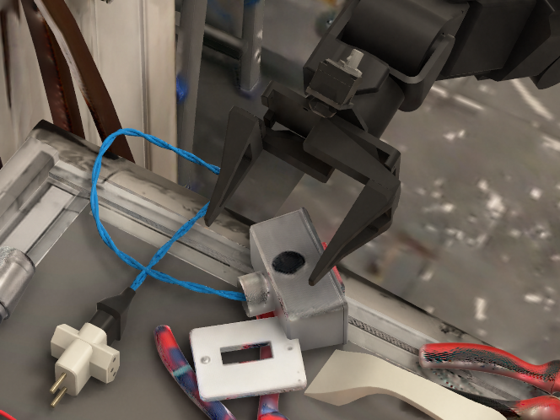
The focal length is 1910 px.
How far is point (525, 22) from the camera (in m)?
1.475
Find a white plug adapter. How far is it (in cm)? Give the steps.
Pixel: (69, 341)
Edge pixels: (51, 338), (119, 353)
Size in pixels = √((119 - 51)² + (353 - 338)²) = 70 px
Physical size ≈ 4.9 cm
Distance = focal length × physical size / size in pixels = 1910 × 4.9 / 70 = 133.7 cm
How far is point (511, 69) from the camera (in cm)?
149.4
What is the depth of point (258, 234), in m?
1.378
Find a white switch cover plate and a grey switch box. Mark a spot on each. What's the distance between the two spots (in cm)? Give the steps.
White switch cover plate: pixel (263, 371), depth ≈ 133.8 cm
Grey switch box: pixel (293, 237), depth ≈ 137.8 cm
Offset across the image ≈ 9.6 cm
Depth offset = 137.8 - 133.8 = 4.0 cm
Distance = √(offset across the image² + depth offset²) = √(9.6² + 4.0²) = 10.4 cm
